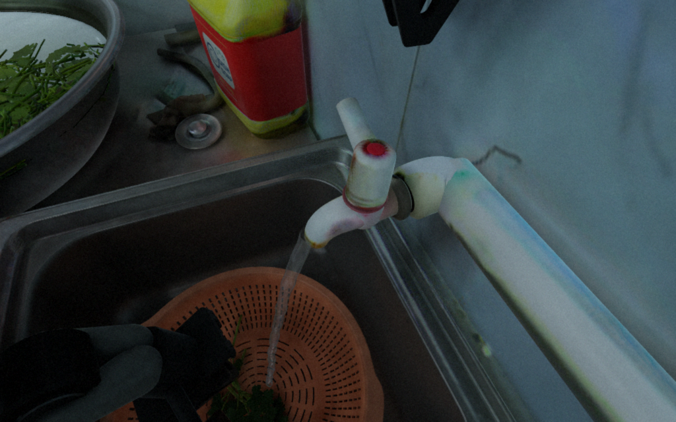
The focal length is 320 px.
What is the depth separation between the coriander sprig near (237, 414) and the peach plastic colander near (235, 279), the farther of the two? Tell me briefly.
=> 2.9in behind.
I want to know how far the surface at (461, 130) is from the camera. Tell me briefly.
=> 9.6in from the camera.
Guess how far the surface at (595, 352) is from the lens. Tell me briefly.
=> 5.8in from the camera.
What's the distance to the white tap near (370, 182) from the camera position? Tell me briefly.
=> About 7.1in.
